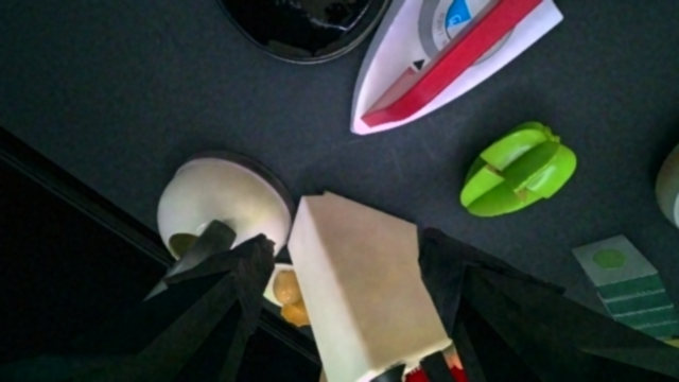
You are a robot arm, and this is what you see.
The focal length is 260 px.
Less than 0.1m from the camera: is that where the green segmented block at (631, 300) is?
no
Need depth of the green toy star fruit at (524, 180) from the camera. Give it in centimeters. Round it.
around 15cm
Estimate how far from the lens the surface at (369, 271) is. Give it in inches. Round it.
around 7in
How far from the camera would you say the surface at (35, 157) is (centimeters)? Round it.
around 29cm
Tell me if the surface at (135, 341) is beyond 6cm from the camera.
no
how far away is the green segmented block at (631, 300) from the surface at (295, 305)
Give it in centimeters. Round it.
around 31cm
